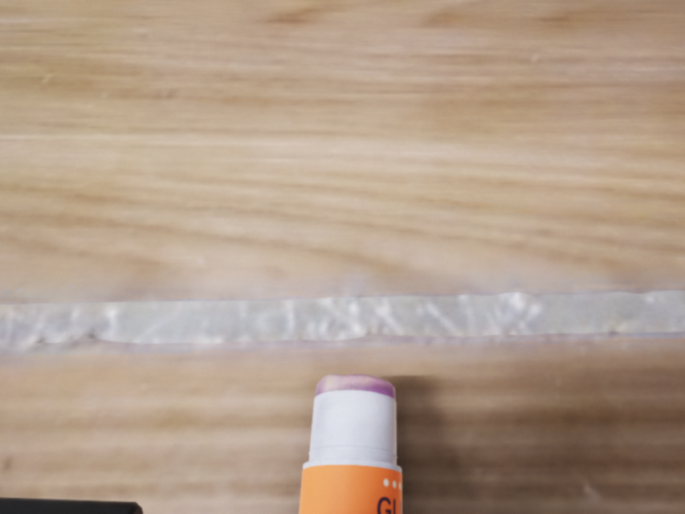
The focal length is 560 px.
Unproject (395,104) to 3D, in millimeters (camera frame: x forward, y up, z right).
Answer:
(267, 73, 25)

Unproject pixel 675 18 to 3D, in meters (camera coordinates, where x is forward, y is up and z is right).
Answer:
(0.295, 0.128, 0.179)

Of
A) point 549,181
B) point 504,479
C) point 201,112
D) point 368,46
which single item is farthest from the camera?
point 368,46

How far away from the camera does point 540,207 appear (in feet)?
0.77

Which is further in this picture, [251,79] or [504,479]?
[251,79]

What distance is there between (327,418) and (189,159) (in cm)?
14.7

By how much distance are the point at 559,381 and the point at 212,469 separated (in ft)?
0.41

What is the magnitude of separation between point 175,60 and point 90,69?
41 mm

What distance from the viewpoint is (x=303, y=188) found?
0.24 meters

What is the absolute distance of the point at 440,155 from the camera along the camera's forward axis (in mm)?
251

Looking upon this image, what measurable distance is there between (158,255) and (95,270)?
0.03 meters

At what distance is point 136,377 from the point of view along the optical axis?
20.3 cm

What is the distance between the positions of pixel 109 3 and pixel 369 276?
0.710ft

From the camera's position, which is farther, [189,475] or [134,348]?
[134,348]

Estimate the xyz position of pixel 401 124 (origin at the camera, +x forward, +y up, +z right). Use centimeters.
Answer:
(26.1, 6.2, 2.7)

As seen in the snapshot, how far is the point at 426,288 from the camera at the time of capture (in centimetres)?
21.8

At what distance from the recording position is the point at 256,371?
203 millimetres

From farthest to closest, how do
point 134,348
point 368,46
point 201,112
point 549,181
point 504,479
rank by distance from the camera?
point 368,46, point 201,112, point 549,181, point 134,348, point 504,479

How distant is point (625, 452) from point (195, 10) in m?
0.29

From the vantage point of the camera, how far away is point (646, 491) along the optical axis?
180 mm

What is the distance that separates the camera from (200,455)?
18.9 cm

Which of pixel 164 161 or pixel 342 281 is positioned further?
pixel 164 161

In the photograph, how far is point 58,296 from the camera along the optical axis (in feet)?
0.72
